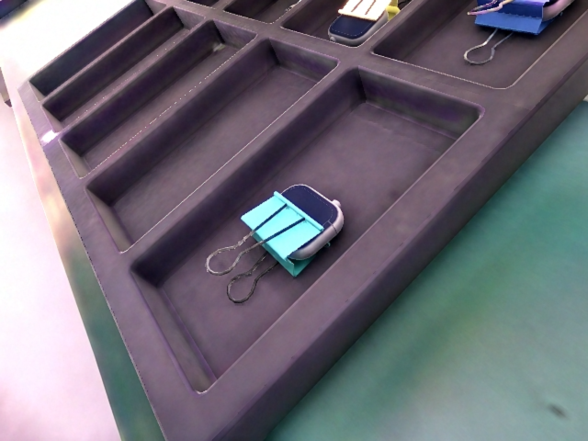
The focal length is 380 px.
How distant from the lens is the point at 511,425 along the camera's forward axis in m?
0.134

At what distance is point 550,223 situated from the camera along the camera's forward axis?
16.9cm

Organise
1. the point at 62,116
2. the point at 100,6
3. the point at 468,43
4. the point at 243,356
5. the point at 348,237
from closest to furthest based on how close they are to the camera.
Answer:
1. the point at 243,356
2. the point at 348,237
3. the point at 468,43
4. the point at 62,116
5. the point at 100,6

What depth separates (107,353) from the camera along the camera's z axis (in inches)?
8.73

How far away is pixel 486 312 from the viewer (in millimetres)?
158

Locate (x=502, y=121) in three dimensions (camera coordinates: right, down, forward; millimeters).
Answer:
(97, -46, 174)

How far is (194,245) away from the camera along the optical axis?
0.236m

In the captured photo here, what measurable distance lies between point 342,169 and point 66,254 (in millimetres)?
224

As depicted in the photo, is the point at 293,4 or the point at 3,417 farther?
the point at 3,417

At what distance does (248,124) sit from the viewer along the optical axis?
0.296 meters

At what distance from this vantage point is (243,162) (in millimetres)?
230

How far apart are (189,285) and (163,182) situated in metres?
0.106

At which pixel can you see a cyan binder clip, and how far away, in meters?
[274, 235], 0.193 meters

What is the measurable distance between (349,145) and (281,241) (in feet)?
0.285

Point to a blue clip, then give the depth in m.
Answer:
(497, 22), 0.245 m

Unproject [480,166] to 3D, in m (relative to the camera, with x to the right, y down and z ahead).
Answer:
(0.082, -0.024, 0.165)

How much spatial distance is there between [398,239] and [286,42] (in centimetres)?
20.6

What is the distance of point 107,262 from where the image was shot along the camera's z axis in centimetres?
22.3

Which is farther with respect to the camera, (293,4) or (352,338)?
(293,4)
